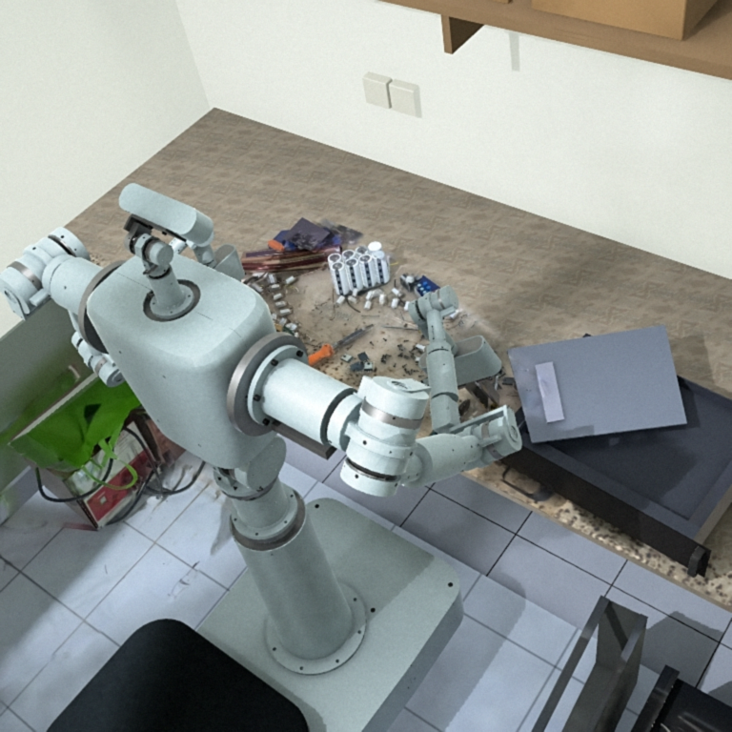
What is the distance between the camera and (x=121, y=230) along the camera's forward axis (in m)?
2.727

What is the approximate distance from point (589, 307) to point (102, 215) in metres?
1.477

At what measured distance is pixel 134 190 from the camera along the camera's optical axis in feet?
4.433

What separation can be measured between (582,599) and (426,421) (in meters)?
0.852

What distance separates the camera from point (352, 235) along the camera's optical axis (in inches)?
100.41

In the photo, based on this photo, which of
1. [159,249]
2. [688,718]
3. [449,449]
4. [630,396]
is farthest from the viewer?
[688,718]

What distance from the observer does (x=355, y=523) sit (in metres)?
2.434

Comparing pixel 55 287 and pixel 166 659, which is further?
pixel 166 659

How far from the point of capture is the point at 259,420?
4.561 ft

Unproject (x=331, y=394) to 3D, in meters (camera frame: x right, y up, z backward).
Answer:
(-0.050, -0.040, -1.317)

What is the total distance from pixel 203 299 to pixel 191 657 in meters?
1.091

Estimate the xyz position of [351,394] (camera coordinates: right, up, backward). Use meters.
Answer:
(-0.022, -0.041, -1.353)

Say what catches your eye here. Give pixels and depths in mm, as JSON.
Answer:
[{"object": "grey cover", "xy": [550, 374], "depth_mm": 1948}, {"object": "dark rectangular block", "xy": [303, 229], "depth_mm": 2522}, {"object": "white capacitor bank", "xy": [346, 275], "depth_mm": 2360}, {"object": "green bag", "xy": [48, 438], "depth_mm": 2741}]

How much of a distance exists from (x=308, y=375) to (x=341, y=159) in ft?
5.161

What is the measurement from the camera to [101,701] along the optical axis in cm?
211.6

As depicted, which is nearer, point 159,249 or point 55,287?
point 159,249

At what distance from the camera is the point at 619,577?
8.525ft

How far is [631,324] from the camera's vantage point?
218.5 cm
